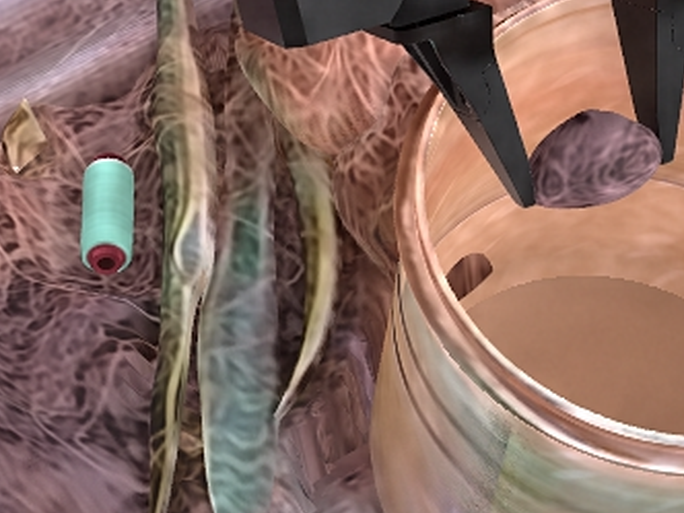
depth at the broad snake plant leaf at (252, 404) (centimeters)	97.5
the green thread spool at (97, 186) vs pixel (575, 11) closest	pixel (575, 11)
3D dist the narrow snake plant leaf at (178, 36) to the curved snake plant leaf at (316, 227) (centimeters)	11.7
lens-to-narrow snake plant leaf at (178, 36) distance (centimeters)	106.6
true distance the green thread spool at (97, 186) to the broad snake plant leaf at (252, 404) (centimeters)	11.0
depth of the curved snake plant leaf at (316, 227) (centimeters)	100.2
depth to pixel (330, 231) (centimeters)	100.2
